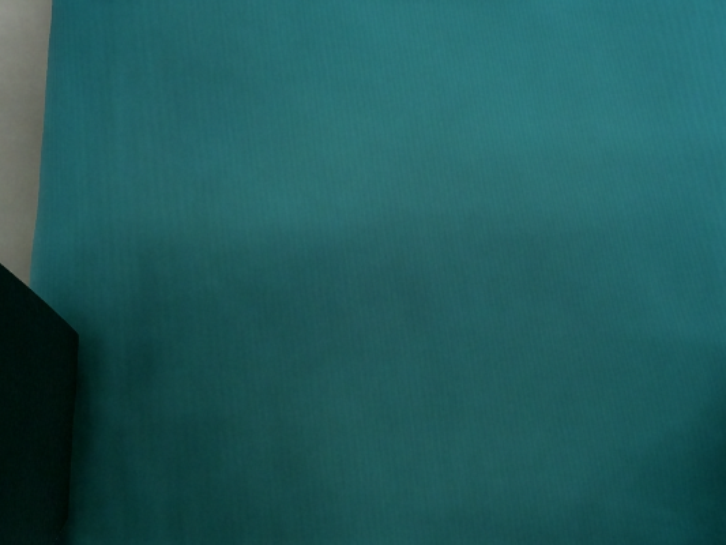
Question: How far back from the lens is the spot at pixel <82, 470> (mm)?
Answer: 95 millimeters.

Question: Along the viewing direction, how far away is the spot at pixel <598, 436> (mm)?
Answer: 103 millimeters.

Question: How far away does the spot at pixel <488, 38> sit from the point where this was shot (mm)?
Answer: 109 millimeters.

Question: Camera-to-spot at pixel <541, 390> range (mm)?
Answer: 103 millimeters.

